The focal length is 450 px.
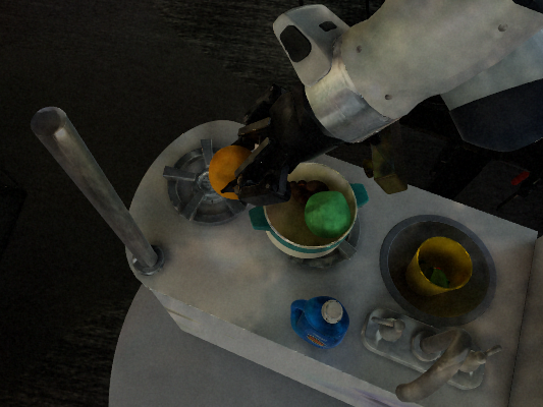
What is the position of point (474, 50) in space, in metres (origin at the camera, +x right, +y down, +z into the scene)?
(0.135, -0.102, 0.306)

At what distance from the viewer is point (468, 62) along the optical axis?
31.6 centimetres

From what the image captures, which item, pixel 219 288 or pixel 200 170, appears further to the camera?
pixel 200 170

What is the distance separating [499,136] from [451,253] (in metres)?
0.313

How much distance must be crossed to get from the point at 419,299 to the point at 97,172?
0.520m

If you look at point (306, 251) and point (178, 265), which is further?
point (178, 265)

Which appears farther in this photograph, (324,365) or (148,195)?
(148,195)

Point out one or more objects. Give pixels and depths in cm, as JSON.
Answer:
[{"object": "yellow container", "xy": [446, 259], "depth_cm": 68.7}, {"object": "green toy", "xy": [332, 212], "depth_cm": 58.7}, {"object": "blue bottle", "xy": [316, 335], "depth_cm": 54.4}]

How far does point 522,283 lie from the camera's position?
2.154 feet

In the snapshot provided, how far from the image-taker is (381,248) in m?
0.663

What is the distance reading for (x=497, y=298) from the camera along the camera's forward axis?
645 mm

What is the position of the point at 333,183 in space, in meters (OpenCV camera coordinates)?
(0.087, -0.028, 0.638)

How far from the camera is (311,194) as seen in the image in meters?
0.641

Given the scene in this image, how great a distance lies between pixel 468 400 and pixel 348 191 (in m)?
0.306

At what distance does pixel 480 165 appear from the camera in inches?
52.60

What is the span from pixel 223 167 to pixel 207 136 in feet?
0.750

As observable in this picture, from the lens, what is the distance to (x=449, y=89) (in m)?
0.347

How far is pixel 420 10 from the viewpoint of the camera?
12.18 inches
